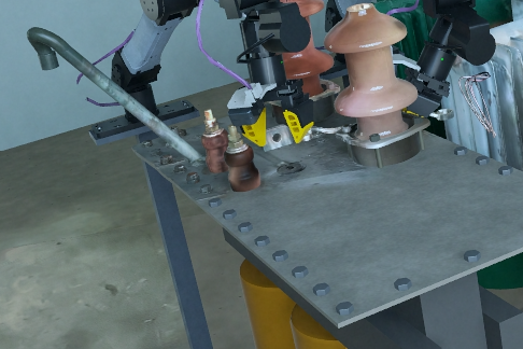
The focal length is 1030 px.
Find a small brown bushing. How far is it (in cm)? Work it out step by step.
Position in the image: (242, 156)
Endpoints: (225, 160), (253, 154)
Size in pixels = sqrt((253 - 225)^2 + (160 - 154)^2) = 29 px
True size: about 4.5 cm
Depth = focal length * true size / size in pixels = 1030 * 4.5 / 29 = 159.8 cm
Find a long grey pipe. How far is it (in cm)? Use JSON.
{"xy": [48, 38], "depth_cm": 161.8}
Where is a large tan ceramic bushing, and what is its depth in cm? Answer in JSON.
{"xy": [373, 83], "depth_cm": 158.9}
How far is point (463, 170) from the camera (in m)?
1.540
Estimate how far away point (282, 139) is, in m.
1.777
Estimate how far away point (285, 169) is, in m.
1.657
